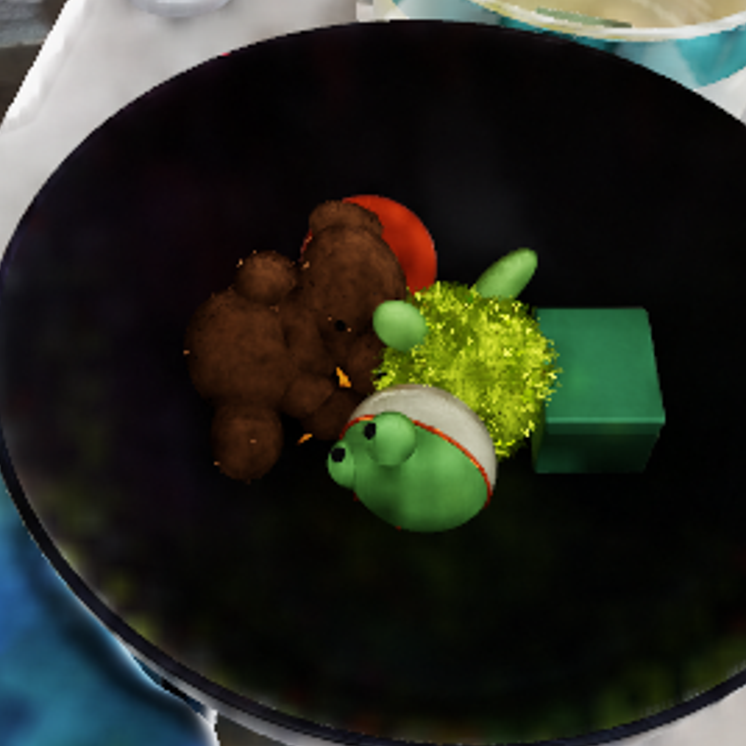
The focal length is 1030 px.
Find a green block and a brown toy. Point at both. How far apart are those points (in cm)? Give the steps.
Green block: at (619, 354), depth ≈ 23.6 cm
Brown toy: at (279, 340), depth ≈ 22.6 cm
Offset in the image plane ≈ 7.6 cm
Depth offset = 23.6 - 22.6 = 1.0 cm
Distance = √(offset in the image plane² + depth offset²) = √(7.6² + 1.0²) = 7.7 cm
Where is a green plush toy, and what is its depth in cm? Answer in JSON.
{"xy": [405, 469], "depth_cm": 20.2}
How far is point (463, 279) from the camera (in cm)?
27.3
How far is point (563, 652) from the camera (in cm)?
22.3
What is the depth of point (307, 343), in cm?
22.7
